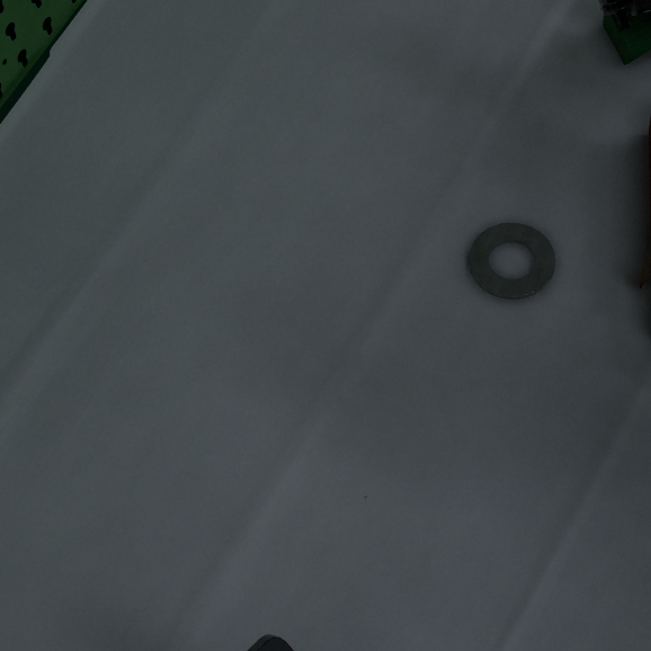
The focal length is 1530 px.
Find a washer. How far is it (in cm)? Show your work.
Location: (482, 251)
Edge pixels: (468, 261), (555, 261)
Size in pixels = 555 - 468 = 87 px
Real size ≈ 8.2 cm
Depth = focal length * real size / size in pixels = 1530 * 8.2 / 87 = 144.2 cm
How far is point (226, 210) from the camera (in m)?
1.60
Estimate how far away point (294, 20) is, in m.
1.71
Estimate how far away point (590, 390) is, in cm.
141.3
